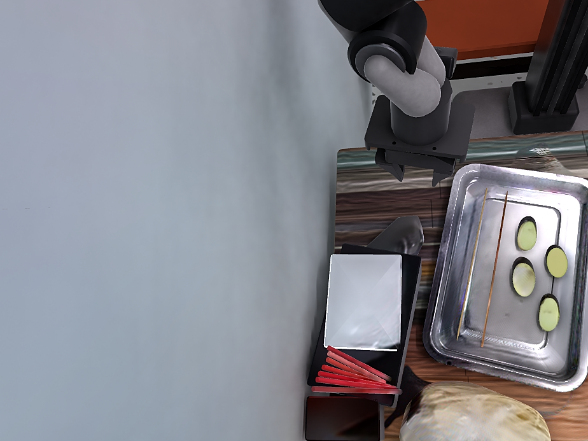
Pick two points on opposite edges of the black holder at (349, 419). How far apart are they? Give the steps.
Real size: about 10.1 cm
Opposite edges: (305, 416), (384, 418)
Size in pixels = sqrt((384 - 305)^2 + (418 - 416)^2) = 79 px
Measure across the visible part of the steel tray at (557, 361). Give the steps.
Real size: about 30.7 cm
Opposite edges: (501, 377), (529, 170)
Size in pixels = sqrt((529 - 501)^2 + (377 - 170)^2) = 209 px
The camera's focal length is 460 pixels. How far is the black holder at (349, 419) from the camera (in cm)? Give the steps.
Distance from the camera = focal length * real size / size in pixels = 460 * 10.1 / 79 = 58.8 cm
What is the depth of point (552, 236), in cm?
66.0
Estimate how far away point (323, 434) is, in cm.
55.5
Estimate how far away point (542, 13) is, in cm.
118.8
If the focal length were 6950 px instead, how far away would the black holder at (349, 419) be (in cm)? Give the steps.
Distance from the camera = focal length * real size / size in pixels = 6950 * 10.1 / 79 = 888.5 cm
